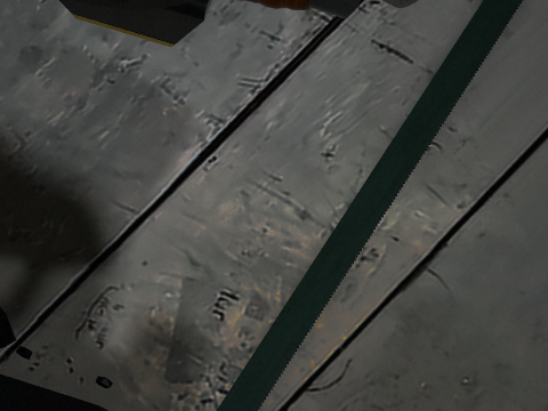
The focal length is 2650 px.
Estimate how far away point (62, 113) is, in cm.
98.6
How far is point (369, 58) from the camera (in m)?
0.990
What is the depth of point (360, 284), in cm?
95.8
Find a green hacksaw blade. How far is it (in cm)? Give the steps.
Position in the image: (451, 72)
Edges: (356, 196), (384, 214)
Apparent size = √((384 - 356)² + (214 - 196)²) = 33 px
Actual size ≈ 1.2 cm
Depth = focal length × actual size / apparent size = 2650 × 1.2 / 33 = 96.4 cm
